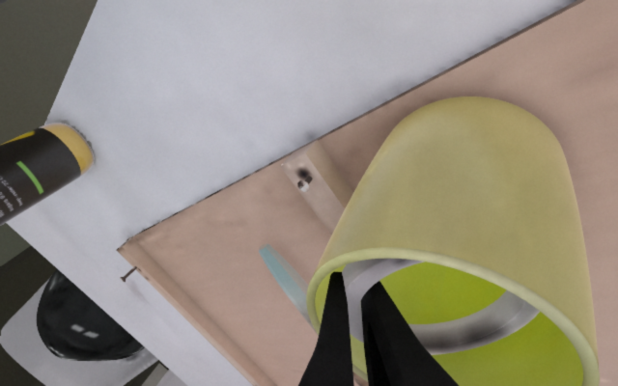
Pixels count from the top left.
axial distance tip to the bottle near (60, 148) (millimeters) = 169
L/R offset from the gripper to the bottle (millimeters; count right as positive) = -215
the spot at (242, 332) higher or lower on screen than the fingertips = lower
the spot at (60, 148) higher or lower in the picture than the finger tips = higher
